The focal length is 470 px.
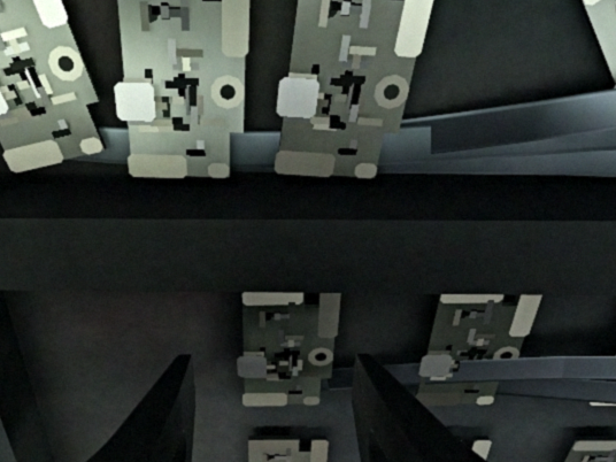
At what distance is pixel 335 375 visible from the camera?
0.12 meters

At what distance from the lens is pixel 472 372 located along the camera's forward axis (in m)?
0.12

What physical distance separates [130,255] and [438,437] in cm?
5.6

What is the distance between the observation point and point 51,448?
0.13m

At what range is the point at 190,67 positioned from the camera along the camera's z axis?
7.4cm

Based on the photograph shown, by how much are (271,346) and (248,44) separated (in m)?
0.07

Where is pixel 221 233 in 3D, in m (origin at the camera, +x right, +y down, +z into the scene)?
(-0.017, 0.000, 0.080)

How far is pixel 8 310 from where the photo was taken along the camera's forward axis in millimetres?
101

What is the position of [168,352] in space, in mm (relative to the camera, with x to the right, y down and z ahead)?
(-37, 29, 113)

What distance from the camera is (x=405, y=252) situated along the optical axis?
0.09m

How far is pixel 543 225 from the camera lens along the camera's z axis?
0.09 m

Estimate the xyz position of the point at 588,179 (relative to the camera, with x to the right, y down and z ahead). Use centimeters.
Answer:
(5.1, -1.1, 9.9)

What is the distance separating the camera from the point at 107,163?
0.277 ft

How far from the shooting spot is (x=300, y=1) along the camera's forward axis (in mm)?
72
